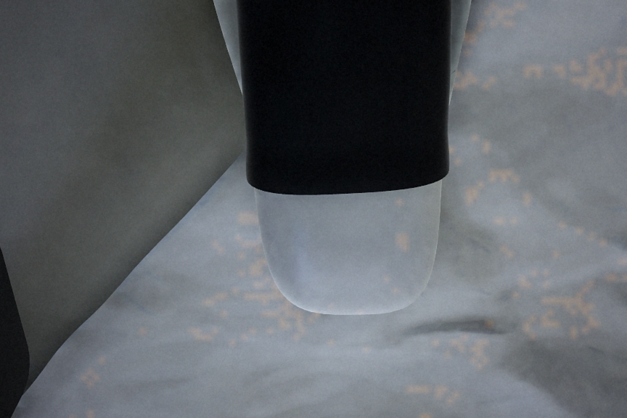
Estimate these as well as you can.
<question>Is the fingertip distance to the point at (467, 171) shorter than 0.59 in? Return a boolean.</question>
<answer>false</answer>
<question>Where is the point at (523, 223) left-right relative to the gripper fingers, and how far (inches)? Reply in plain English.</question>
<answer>It comes to 1.0 in right.</answer>
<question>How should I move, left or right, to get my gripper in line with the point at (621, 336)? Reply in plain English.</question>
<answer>I'd say right.</answer>
